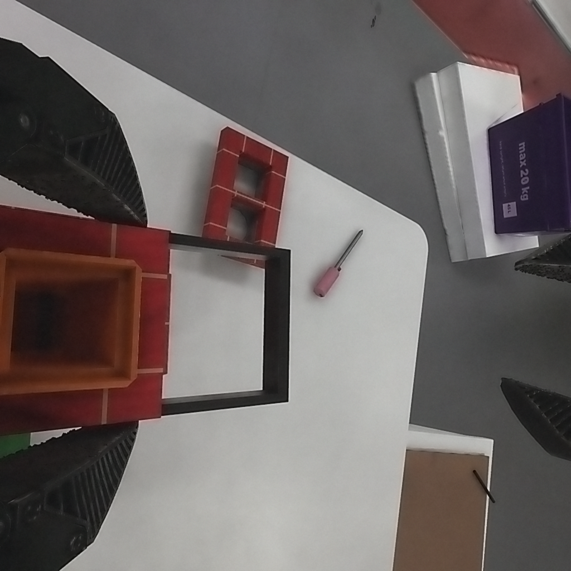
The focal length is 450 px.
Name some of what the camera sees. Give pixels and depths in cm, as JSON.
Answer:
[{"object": "chimney flue liner", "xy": [96, 313], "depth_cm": 17.4}, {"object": "pink-handled rod", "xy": [322, 286], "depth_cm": 54.8}, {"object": "chimney crown", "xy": [259, 211], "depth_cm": 49.8}, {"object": "black u-shaped bracket", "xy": [276, 293], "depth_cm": 22.3}]

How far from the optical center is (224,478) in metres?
0.47

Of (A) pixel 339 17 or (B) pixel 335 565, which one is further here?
(A) pixel 339 17

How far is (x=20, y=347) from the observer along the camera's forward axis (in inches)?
8.92

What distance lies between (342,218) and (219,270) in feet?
0.67

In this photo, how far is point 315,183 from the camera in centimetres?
57.5

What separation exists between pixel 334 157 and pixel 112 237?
5.403 ft

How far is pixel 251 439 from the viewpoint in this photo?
49.4 cm

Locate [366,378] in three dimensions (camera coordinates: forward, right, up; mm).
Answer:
(610, 111, -127)

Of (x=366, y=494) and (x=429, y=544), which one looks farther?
(x=429, y=544)

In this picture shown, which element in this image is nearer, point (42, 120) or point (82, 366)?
point (42, 120)

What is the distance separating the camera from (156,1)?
131.5 cm

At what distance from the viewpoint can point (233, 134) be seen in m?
0.47

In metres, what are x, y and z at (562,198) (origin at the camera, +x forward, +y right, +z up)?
(1.782, 1.103, 0.345)

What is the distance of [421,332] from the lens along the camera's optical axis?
6.462 ft

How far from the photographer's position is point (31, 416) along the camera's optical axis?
14.4 centimetres

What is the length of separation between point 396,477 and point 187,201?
47.3 cm

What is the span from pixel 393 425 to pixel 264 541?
243 millimetres
